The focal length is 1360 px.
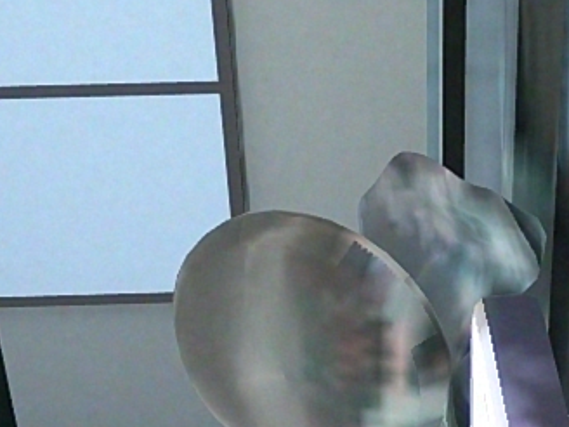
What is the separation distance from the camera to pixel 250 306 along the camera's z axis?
0.638 m

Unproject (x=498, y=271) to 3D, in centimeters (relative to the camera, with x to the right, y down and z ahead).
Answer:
(10.2, 2.8, 64.1)

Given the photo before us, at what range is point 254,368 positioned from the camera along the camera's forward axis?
25.72 inches

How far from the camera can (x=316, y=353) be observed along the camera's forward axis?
630 millimetres

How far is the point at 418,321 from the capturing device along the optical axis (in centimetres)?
61.4

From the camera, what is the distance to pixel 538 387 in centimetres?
18.3

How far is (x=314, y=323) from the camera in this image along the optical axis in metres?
0.624

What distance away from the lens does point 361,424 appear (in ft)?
2.103

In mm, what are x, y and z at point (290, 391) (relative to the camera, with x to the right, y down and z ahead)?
(3, 85, 648)

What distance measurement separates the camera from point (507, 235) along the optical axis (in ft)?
2.000

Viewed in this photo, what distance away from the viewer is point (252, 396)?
2.176ft
